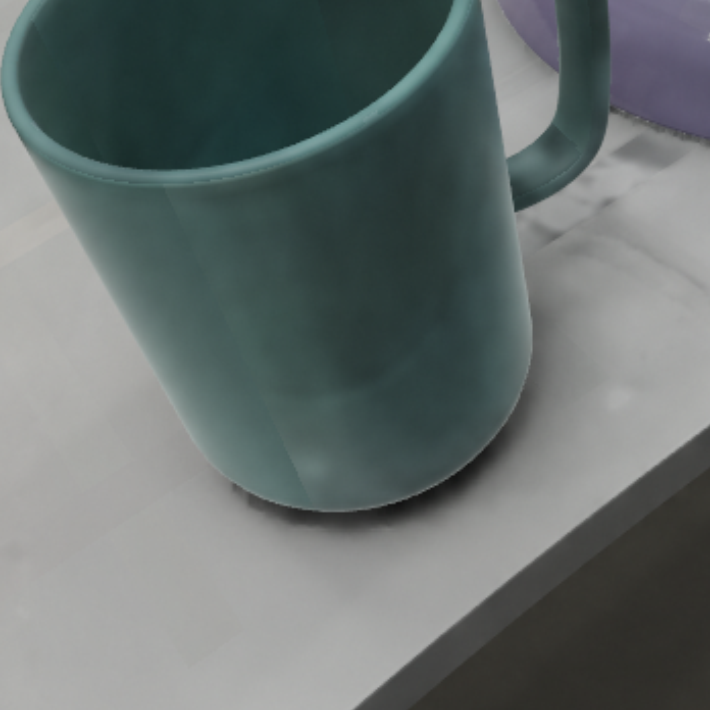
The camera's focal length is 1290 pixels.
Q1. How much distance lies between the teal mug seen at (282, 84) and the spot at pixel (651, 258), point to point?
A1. They're about 8.9 cm apart.

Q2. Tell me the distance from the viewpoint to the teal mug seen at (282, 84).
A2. About 25.6 cm from the camera.

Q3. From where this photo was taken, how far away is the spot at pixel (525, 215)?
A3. Estimated at 29.6 cm.

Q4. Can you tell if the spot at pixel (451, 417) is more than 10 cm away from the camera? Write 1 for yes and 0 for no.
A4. 1

